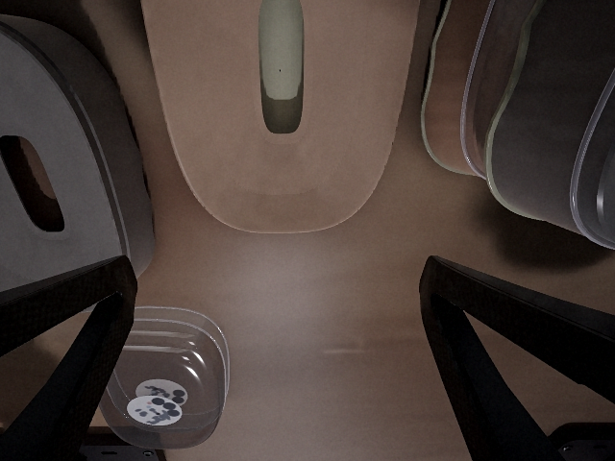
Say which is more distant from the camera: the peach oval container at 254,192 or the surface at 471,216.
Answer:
The surface at 471,216.
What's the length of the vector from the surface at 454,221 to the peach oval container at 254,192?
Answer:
12.6 centimetres.
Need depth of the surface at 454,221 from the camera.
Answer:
17.5 centimetres.
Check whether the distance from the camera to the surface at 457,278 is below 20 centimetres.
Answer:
Yes.
